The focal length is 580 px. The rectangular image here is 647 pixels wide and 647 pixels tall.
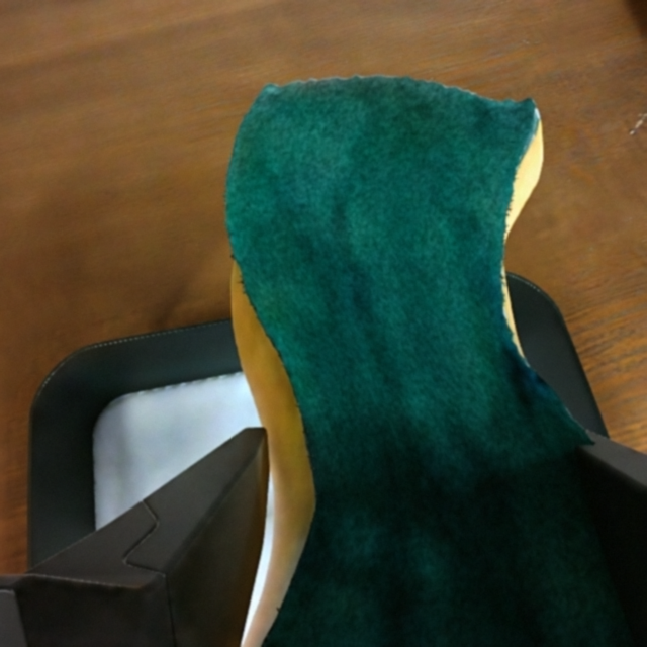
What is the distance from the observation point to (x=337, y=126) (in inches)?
4.70

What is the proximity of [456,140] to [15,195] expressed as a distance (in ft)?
0.815

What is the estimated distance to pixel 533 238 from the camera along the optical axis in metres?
0.264

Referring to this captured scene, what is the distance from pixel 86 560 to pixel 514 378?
6.9cm

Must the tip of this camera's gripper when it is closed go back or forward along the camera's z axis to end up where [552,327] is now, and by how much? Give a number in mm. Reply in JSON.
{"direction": "forward", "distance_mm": 93}

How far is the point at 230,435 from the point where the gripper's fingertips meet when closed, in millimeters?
123

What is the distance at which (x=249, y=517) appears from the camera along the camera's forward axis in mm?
91

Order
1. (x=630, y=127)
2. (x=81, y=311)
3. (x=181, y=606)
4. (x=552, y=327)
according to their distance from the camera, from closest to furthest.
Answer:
(x=181, y=606) → (x=552, y=327) → (x=81, y=311) → (x=630, y=127)

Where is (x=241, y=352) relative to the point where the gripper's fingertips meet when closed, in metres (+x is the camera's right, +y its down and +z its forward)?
(-0.031, -0.018, 0.018)

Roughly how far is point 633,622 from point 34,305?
0.838 ft

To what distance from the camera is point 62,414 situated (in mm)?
209

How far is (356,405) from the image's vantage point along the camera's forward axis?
0.322ft

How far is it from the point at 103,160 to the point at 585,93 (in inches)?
9.67

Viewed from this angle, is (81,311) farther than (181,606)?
Yes

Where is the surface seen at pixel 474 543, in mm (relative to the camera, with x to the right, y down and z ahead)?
(23, 33, 89)

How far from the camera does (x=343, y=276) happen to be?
4.29 inches

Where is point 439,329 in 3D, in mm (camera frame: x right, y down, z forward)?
(20, 1, 103)

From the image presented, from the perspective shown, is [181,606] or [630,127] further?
[630,127]

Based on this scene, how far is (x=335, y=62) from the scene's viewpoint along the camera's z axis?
1.025ft

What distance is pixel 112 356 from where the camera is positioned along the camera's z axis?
21.0 centimetres

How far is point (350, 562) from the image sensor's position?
87mm

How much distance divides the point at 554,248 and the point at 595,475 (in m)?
0.194

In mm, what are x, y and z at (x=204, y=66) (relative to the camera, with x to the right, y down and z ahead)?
(-64, -139, 316)

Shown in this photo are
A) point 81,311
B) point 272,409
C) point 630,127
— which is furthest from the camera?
point 630,127

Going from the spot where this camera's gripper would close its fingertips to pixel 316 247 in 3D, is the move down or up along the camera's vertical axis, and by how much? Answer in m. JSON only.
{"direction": "up", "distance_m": 0.039}

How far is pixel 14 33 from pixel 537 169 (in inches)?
12.80
